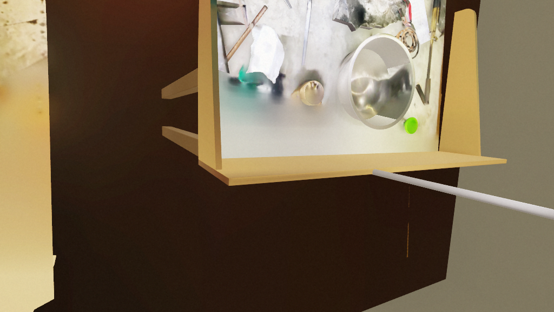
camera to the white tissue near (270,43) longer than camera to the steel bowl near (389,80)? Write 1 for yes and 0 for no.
0
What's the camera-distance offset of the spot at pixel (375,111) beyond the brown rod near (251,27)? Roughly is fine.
20cm
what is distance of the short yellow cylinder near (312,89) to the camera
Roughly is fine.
70cm
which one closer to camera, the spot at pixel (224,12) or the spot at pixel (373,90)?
The spot at pixel (224,12)
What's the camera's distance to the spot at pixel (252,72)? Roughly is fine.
63cm
